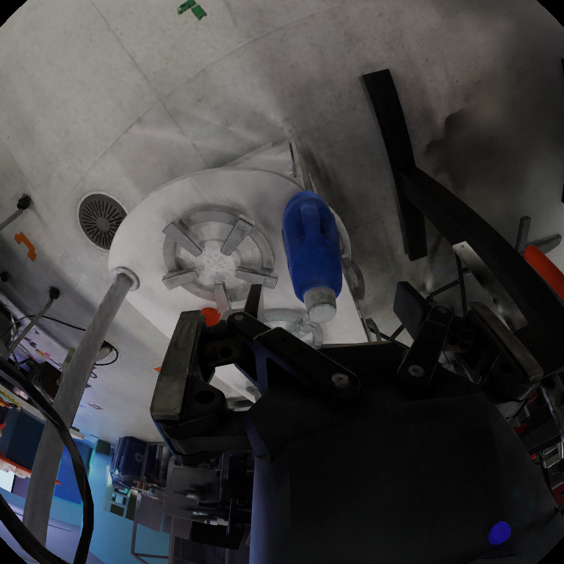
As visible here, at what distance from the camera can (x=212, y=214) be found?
0.817 ft

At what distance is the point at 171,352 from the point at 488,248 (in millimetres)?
429

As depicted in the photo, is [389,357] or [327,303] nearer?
[389,357]

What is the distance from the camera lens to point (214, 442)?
68mm

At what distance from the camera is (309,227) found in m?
0.188

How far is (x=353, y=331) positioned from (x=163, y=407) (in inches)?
14.38

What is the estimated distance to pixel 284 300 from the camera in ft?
1.138

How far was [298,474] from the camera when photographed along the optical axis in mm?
39

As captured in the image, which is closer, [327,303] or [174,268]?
[327,303]

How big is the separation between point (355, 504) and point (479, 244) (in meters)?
0.436

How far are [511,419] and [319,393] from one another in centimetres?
8.5

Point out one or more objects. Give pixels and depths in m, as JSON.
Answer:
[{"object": "blue bottle", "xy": [317, 231], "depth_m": 0.188}]

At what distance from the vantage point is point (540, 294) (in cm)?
22.2

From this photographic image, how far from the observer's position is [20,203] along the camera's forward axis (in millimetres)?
594

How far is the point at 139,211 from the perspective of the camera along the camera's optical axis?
0.831 feet

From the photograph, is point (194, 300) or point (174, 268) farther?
point (194, 300)

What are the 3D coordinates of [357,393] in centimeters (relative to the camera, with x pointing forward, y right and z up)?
(7.0, 2.2, -3.3)

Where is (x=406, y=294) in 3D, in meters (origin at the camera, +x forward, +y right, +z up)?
(0.143, 0.074, -0.007)
